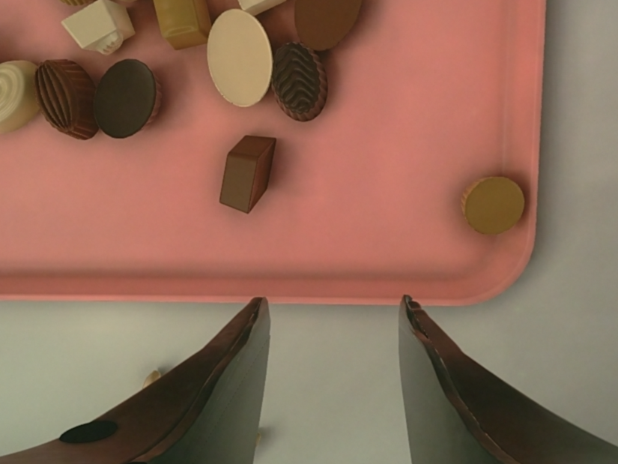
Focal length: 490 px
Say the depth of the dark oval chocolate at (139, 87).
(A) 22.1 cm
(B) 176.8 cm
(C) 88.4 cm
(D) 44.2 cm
A
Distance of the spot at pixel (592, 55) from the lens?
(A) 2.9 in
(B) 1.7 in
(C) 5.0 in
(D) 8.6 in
D
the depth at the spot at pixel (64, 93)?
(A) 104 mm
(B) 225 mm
B
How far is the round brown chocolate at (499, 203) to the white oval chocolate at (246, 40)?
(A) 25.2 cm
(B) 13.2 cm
B
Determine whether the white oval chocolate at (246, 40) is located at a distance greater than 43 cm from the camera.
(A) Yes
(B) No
B
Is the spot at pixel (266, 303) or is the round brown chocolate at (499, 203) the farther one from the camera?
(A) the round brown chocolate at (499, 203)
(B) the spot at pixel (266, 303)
A
